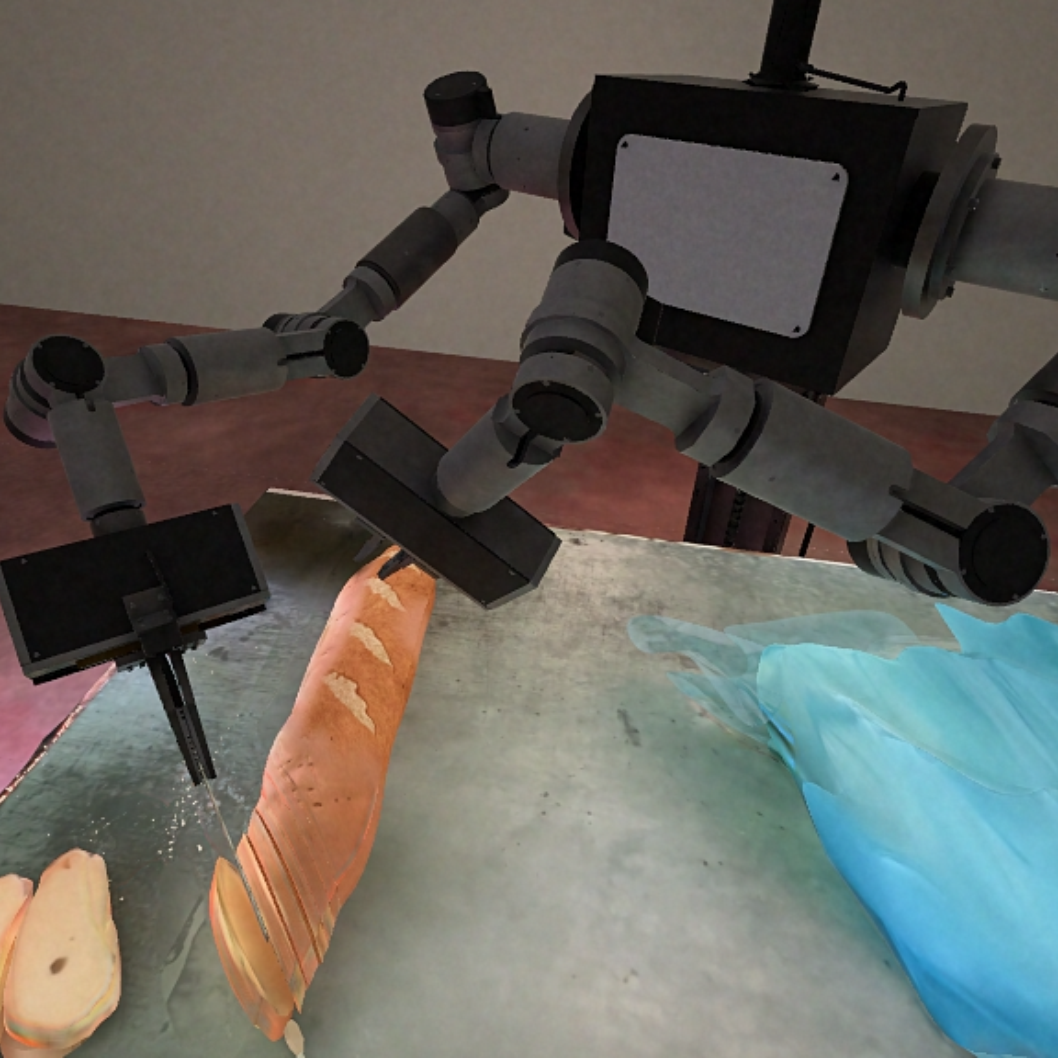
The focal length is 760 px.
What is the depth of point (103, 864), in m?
0.56
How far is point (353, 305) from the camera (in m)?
0.83
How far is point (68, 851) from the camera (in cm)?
55.9
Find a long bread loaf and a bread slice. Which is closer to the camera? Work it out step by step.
Long bread loaf: pixel (349, 669), depth ≈ 67.8 cm
Bread slice: pixel (68, 899), depth ≈ 53.1 cm
Comparison: 53.1 < 67.8
Answer: bread slice
